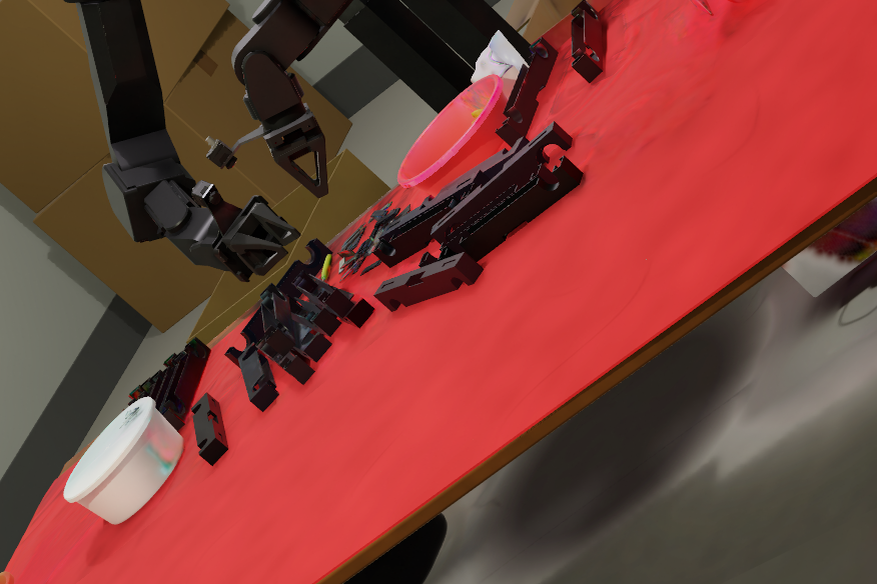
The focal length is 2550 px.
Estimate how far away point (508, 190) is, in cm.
272.8
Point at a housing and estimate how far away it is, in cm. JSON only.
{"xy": [392, 292], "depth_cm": 282.1}
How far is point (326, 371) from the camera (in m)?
2.907
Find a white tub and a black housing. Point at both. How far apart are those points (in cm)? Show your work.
White tub: pixel (124, 496), depth ≈ 312.0 cm
Black housing: pixel (526, 82), depth ≈ 298.4 cm
Difference across the image ≈ 68.8 cm
Depth difference = 312.0 - 298.4 = 13.6 cm
Distance = sqrt(difference across the image^2 + depth difference^2) = sqrt(68.8^2 + 13.6^2) = 70.1 cm
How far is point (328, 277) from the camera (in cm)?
319.1
